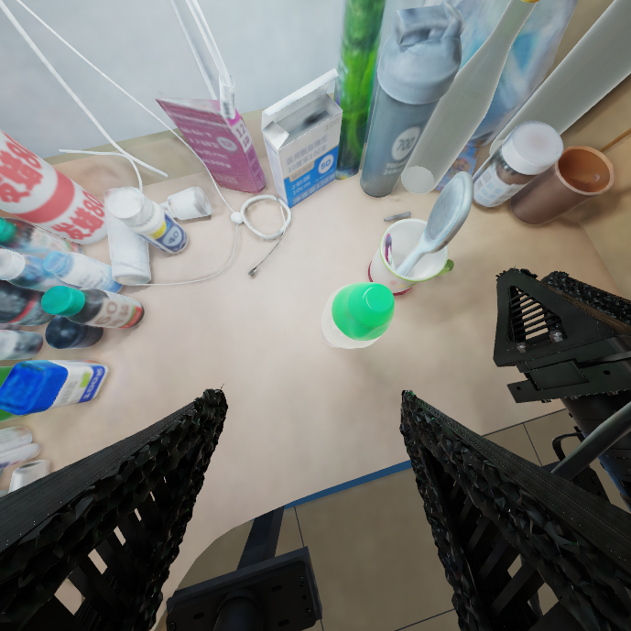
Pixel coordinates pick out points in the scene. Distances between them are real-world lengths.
> I'd like to know the distance between the spot at (32, 194) and the spot at (556, 383).
625 mm
> I'd like to know the distance between the spot at (364, 69) and the spot at (304, 159).
133 mm
> I'd like to know the distance between the spot at (222, 413) and the spot at (252, 595).
396 mm
> The spot at (364, 69) is less than 100 mm from camera, true?
no
